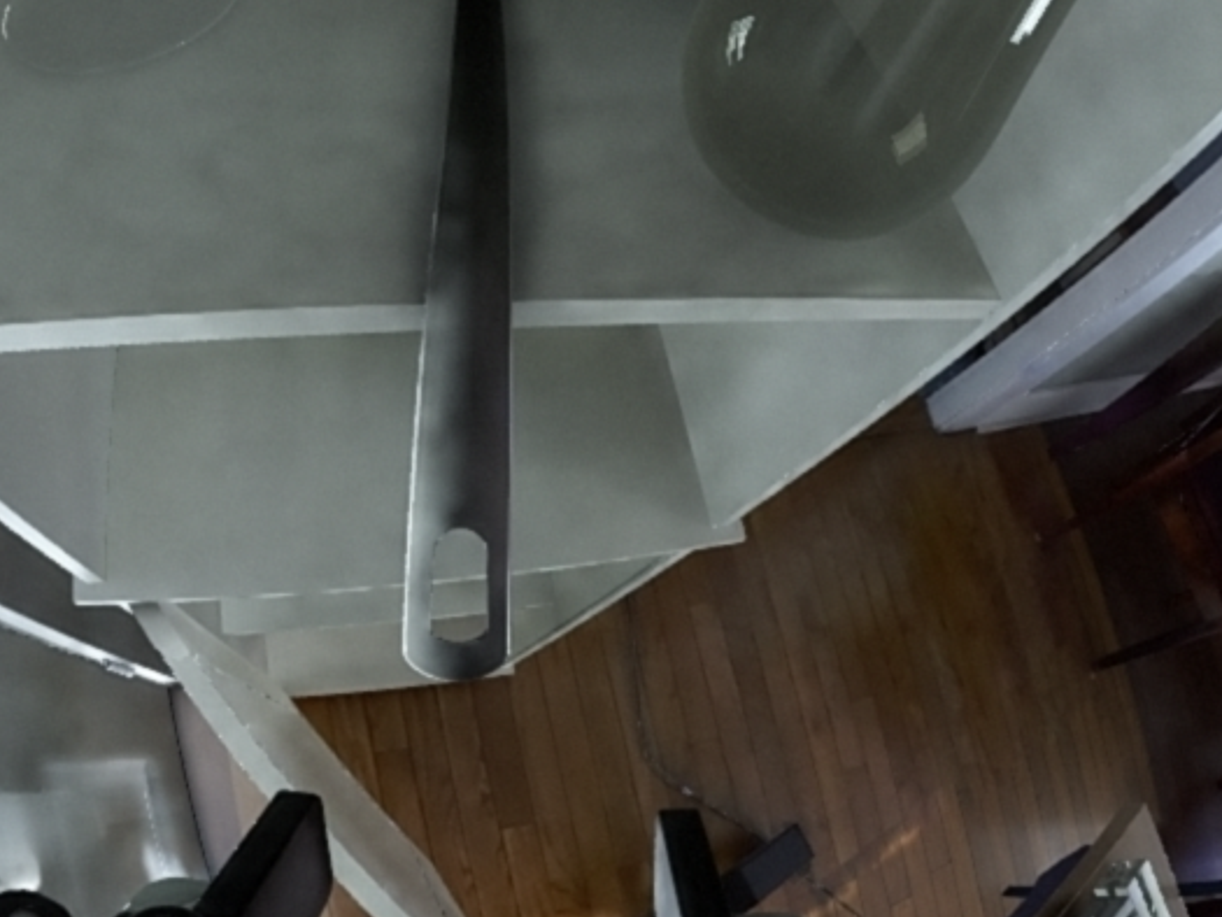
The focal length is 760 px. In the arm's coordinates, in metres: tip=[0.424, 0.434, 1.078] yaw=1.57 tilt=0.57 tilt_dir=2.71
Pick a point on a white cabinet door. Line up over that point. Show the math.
White cabinet door: pixel (259, 762)
Going straight down, the gripper lands at: (382, 755)
Error right in the image ≈ -0.077 m
Error up in the image ≈ 0.000 m
Image right, in the arm's axes = (cos(yaw), sin(yaw)) = (cos(1.57), sin(1.57)) = (0.001, 1.000)
Image up, in the arm's axes = (-sin(yaw), cos(yaw)) = (-1.000, 0.001)
Move = error right × image right + error up × image up = -0.077 × (0.001, 1.000) + 0.000 × (-1.000, 0.001) = (0.000, -0.077) m
Goal = tip + move = (0.424, 0.434) + (0.000, -0.077) = (0.424, 0.357) m
Length of the move = √(0.000² + (-0.077)²) = 0.077 m
Lined up before the move (within 0.02 m)? 0.077 ≥ 0.02, so no
